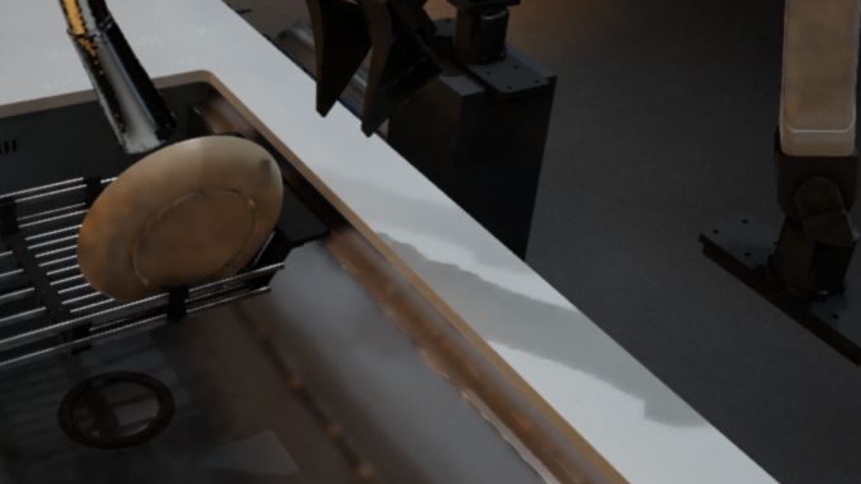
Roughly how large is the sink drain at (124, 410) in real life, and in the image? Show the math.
Physical size ≈ 8.1 cm
Edges: (74, 410), (158, 410)
Size in pixels = 158 − 74 = 84 px
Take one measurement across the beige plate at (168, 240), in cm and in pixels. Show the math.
Physical size ≈ 18.4 cm
Edges: (77, 245), (282, 187)
Size in pixels = √((282 − 77)² + (245 − 187)²) = 213 px
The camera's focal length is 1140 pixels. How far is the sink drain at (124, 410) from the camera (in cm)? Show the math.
Depth = focal length × physical size / size in pixels = 1140 × 8.1 / 84 = 109.9 cm
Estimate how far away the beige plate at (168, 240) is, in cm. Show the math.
Depth = focal length × physical size / size in pixels = 1140 × 18.4 / 213 = 98.5 cm
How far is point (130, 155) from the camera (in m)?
1.275
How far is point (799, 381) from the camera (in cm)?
222.8
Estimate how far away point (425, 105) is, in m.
1.354
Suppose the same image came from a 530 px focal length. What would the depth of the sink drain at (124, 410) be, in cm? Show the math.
Depth = focal length × physical size / size in pixels = 530 × 8.1 / 84 = 51.1 cm
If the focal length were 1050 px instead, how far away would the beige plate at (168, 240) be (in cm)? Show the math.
Depth = focal length × physical size / size in pixels = 1050 × 18.4 / 213 = 90.7 cm
